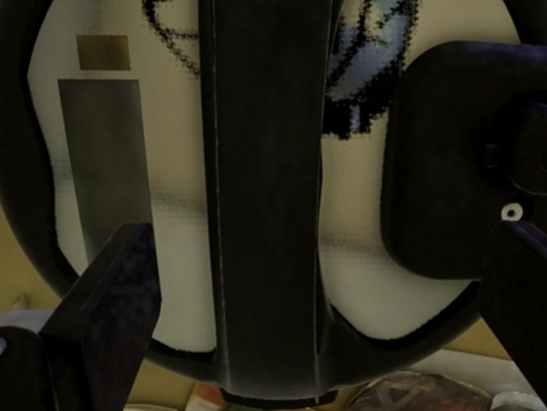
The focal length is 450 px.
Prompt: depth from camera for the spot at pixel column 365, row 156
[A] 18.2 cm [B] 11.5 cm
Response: [A] 18.2 cm

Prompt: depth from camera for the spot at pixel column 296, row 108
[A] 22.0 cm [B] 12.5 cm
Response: [B] 12.5 cm

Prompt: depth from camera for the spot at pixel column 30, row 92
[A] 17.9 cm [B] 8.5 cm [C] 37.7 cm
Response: [A] 17.9 cm

